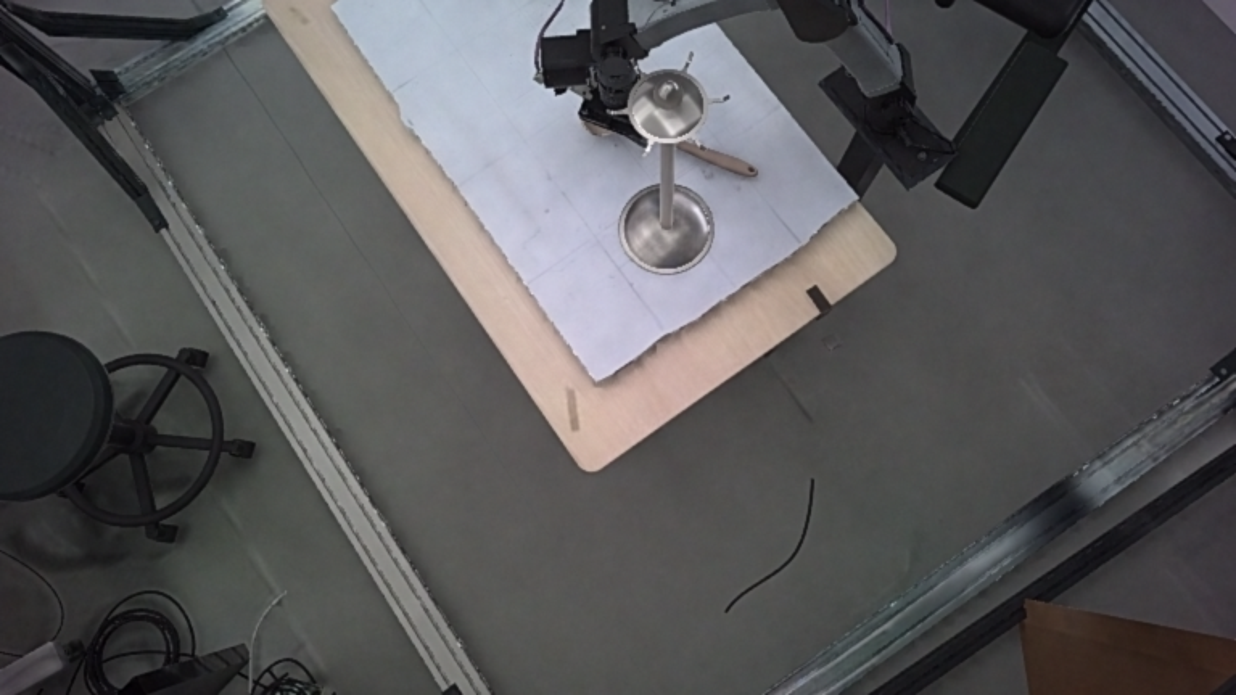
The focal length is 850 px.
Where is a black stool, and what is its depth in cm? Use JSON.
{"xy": [39, 444], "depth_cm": 146.7}
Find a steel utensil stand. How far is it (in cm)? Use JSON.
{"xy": [659, 113], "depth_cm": 92.1}
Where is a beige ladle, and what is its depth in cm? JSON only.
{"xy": [728, 161], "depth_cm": 131.1}
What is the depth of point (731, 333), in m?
1.293
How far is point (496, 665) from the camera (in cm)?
180.0
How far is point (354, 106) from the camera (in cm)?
139.4
